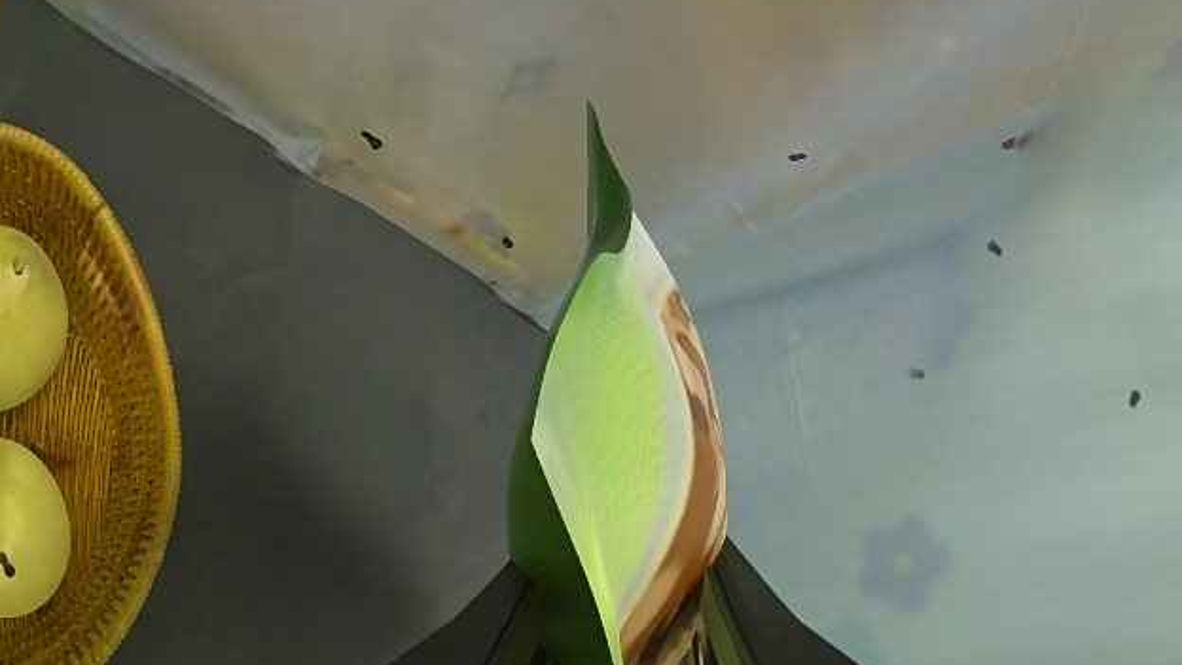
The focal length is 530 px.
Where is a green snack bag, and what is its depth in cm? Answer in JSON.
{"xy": [652, 432], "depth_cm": 6.1}
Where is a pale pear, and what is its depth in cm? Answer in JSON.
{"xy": [55, 521], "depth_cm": 10.5}
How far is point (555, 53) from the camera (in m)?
0.256
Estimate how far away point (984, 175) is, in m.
0.370
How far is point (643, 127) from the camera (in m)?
0.296
